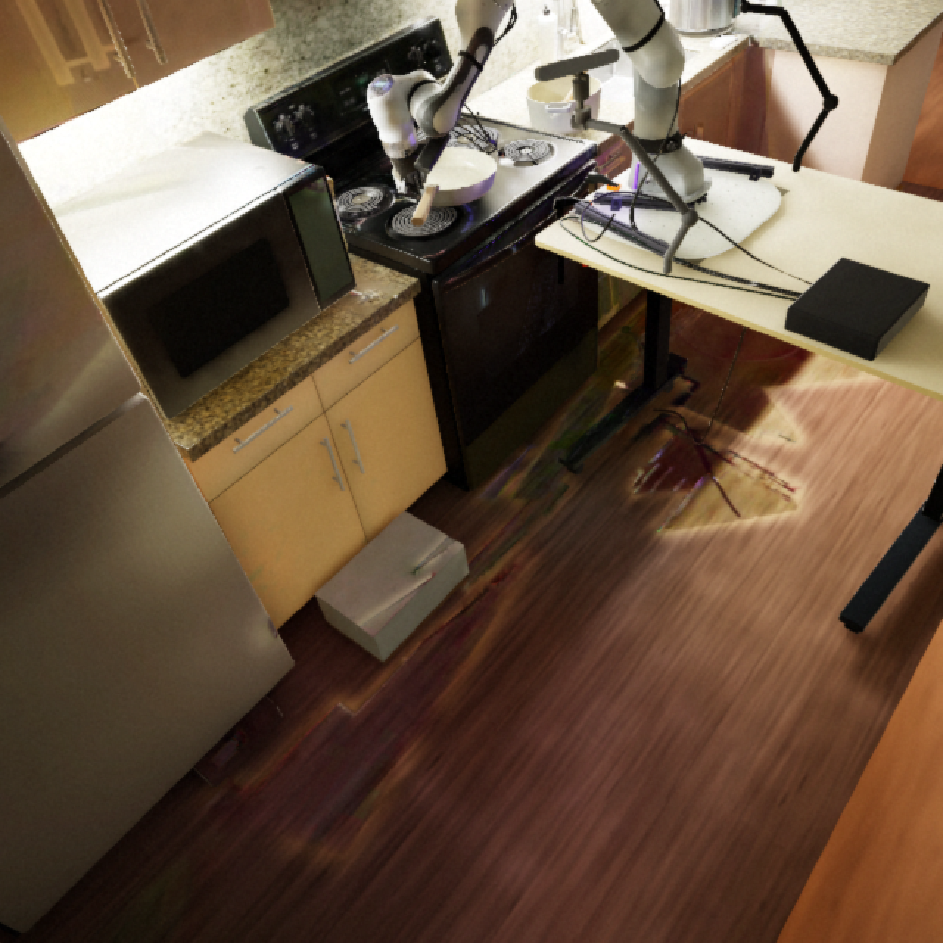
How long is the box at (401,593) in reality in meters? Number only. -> 0.41
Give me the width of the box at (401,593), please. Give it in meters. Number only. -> 0.29
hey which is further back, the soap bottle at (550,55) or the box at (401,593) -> soap bottle
